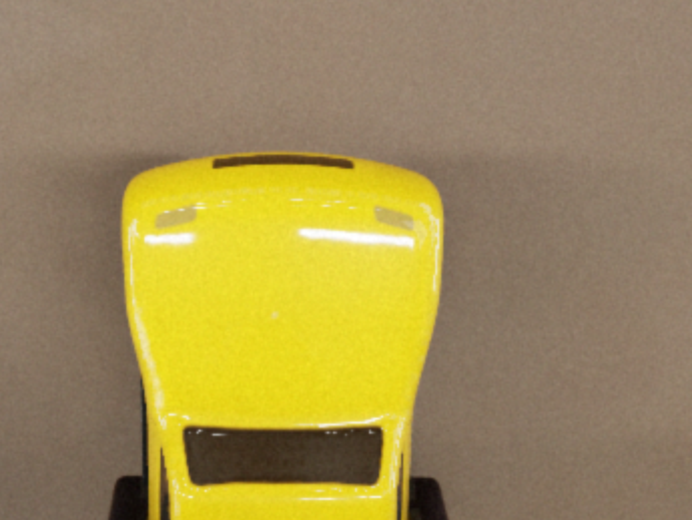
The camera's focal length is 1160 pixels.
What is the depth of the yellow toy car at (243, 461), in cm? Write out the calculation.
Actual span ≈ 4.1 cm
Edges: (142, 461), (411, 461)
Apparent span = 411 − 142 = 269 px
Depth = focal length × actual span / apparent span = 1160 × 4.1 / 269 = 17.7 cm
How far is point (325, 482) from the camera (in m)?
0.163
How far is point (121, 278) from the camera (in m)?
0.242
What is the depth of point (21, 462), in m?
0.256
